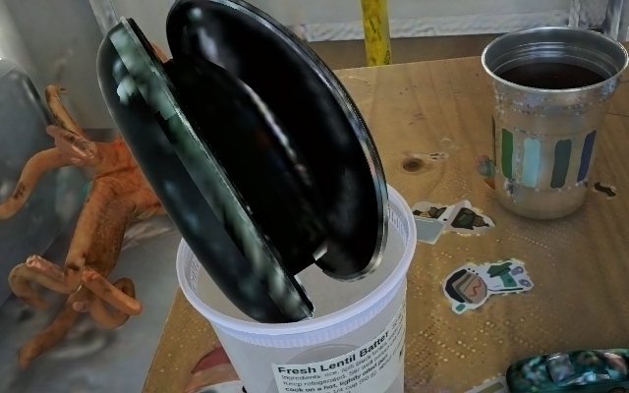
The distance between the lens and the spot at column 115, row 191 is 121.2cm.
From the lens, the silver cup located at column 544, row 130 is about 41.5cm away.
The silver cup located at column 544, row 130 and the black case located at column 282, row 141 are 20.2cm apart.
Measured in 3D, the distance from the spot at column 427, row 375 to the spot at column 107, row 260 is 91.6cm.
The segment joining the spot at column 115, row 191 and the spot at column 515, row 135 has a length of 94.9cm.
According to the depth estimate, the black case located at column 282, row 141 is 31.6cm from the camera.
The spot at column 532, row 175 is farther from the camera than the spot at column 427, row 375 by 6.4cm.
